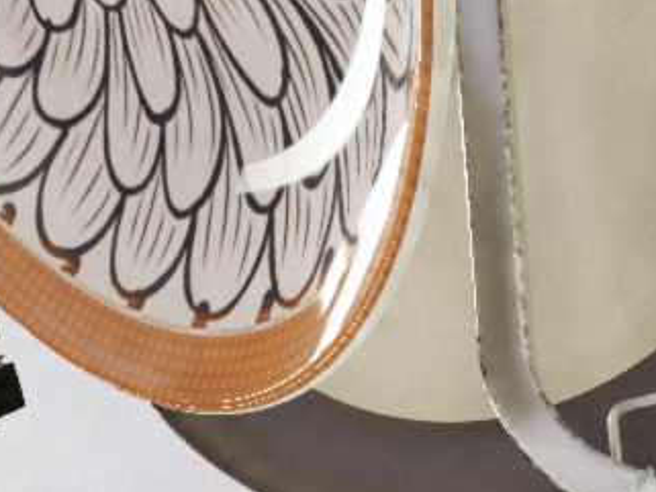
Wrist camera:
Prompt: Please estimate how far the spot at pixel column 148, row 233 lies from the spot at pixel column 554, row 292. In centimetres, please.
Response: 12.6 centimetres

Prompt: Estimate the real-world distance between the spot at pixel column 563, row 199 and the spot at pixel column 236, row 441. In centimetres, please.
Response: 10.3 centimetres

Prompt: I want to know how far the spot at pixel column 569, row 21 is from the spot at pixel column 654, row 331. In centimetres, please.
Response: 8.3 centimetres

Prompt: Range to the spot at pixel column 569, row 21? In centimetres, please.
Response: 35.7 centimetres

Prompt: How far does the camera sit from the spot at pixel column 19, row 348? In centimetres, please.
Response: 91.0 centimetres

